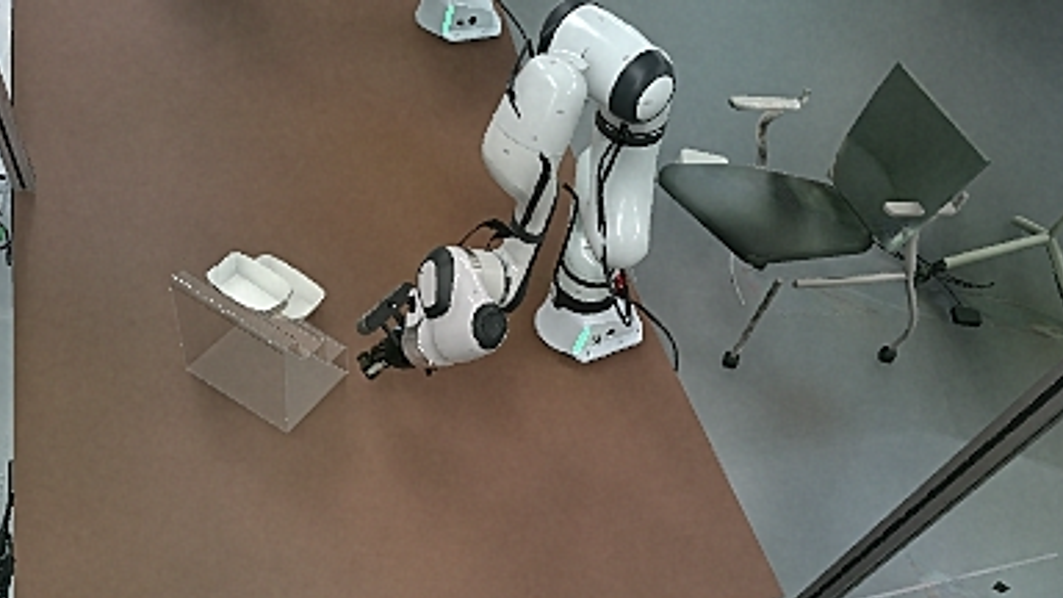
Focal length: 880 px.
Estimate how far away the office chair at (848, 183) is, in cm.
233.0
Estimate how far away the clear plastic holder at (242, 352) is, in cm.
150.5
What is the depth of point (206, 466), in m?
1.475
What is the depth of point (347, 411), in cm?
159.7
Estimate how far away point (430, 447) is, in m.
1.593
